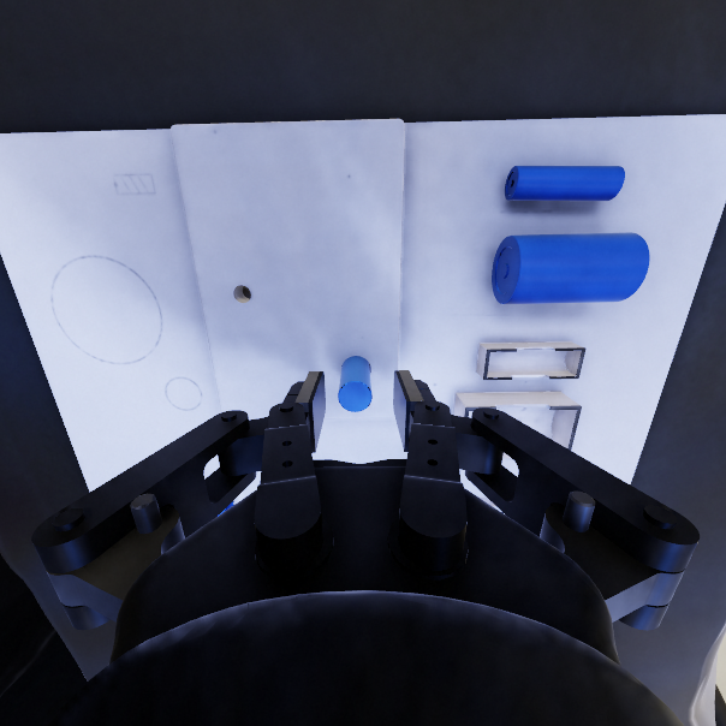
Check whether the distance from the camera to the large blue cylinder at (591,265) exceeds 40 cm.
No.
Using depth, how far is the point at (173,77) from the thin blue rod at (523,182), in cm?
17.3
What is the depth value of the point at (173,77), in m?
0.158
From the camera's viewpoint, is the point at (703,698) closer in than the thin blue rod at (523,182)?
No.
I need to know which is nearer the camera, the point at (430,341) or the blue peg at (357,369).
blue peg at (357,369)
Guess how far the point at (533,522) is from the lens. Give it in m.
0.090
